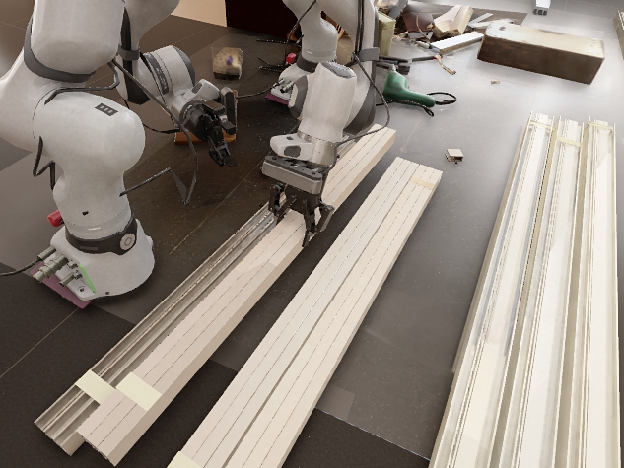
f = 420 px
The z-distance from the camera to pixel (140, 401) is 61.2 cm.
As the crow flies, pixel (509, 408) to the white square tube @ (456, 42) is 164.8 cm.
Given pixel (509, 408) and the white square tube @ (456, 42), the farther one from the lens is the white square tube @ (456, 42).
